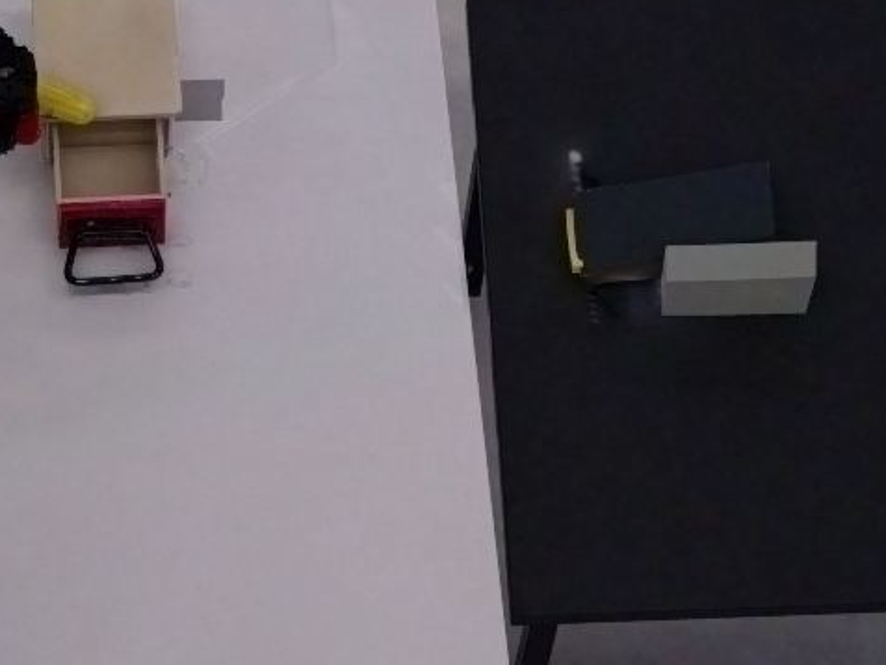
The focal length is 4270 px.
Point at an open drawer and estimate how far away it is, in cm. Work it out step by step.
Location: (101, 194)
Endpoints: (55, 205), (166, 199)
Size in the image = sqrt((166 - 55)**2 + (205 - 199)**2) = 111 px
Real size ~ 11.3 cm
Depth = focal length * real size / size in the image = 4270 * 11.3 / 111 = 434.7 cm
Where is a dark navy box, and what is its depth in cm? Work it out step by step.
Location: (704, 208)
Endpoints: (568, 243), (772, 208)
Size in the image = sqrt((772 - 568)**2 + (243 - 208)**2) = 207 px
Real size ~ 22.2 cm
Depth = focal length * real size / size in the image = 4270 * 22.2 / 207 = 457.9 cm
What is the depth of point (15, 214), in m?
4.464
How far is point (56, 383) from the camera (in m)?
4.381
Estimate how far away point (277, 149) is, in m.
4.528
